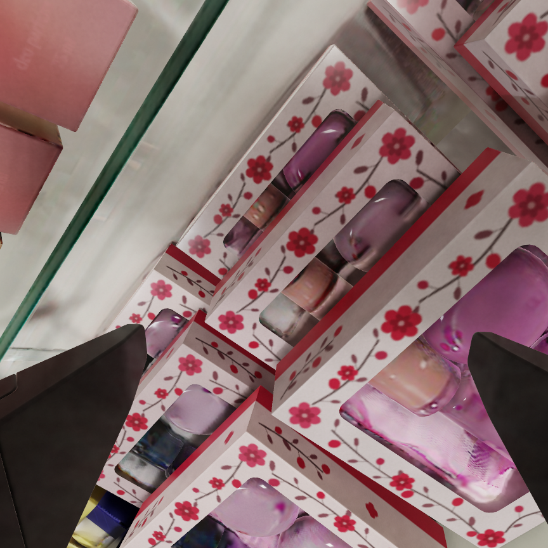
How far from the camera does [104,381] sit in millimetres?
88

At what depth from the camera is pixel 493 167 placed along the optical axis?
179mm

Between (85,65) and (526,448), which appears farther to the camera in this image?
(85,65)

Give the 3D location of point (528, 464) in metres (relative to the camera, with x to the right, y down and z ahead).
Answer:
(0.053, 0.040, 0.087)

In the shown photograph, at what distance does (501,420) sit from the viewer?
0.311 feet

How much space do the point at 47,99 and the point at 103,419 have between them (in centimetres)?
12.5

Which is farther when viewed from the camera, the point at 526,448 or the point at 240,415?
the point at 240,415

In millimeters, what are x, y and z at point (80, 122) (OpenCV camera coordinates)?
(-76, -60, 166)

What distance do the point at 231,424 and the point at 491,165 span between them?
215mm

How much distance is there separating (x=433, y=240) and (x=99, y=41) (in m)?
0.154

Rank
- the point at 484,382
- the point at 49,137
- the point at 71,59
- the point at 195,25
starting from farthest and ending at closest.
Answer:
1. the point at 49,137
2. the point at 71,59
3. the point at 195,25
4. the point at 484,382

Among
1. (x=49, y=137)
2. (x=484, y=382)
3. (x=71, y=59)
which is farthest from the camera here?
(x=49, y=137)

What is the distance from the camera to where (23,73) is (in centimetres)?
14.5

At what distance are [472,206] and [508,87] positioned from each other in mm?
79

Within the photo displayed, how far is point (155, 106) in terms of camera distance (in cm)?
13.7

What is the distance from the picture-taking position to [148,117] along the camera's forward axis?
139 millimetres

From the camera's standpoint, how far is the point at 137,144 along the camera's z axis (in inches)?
5.72

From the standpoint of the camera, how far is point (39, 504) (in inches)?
2.76

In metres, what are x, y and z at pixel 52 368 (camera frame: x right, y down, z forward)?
(-0.041, 0.018, 0.079)

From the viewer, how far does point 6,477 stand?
6.2cm

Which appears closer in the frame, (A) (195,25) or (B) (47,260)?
(A) (195,25)

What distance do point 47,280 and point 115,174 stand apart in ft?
0.190
